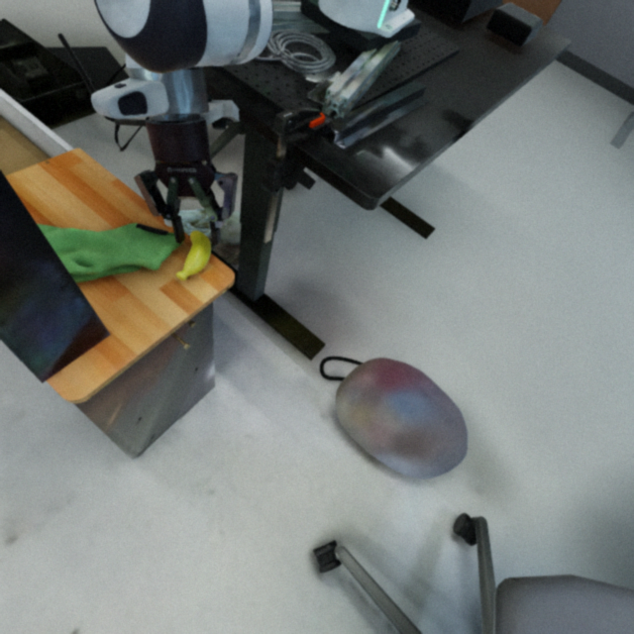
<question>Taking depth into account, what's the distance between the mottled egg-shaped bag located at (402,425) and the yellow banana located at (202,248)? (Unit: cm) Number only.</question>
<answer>70.3</answer>
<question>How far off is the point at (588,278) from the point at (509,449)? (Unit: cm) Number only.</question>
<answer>103.3</answer>
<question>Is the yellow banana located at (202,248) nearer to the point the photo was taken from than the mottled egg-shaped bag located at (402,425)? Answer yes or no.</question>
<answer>yes</answer>
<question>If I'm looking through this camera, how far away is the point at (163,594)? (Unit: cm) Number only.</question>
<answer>82.2</answer>
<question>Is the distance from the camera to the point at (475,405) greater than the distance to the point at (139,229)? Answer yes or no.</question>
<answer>yes</answer>
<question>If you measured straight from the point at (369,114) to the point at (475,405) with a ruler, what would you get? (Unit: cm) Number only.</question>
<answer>98.5</answer>
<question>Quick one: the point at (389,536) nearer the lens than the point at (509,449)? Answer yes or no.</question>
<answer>yes</answer>
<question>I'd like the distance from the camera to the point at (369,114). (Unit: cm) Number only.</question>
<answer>65.8</answer>
